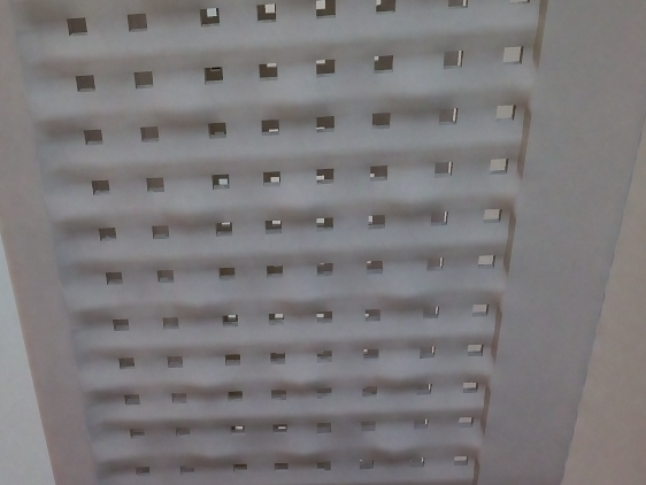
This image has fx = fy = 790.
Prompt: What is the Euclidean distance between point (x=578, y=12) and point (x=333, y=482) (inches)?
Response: 2.3 inches

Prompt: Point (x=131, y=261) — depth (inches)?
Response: 3.1 inches

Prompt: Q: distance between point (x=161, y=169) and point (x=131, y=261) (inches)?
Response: 0.4 inches

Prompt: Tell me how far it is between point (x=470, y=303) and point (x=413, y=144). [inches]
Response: 0.7 inches

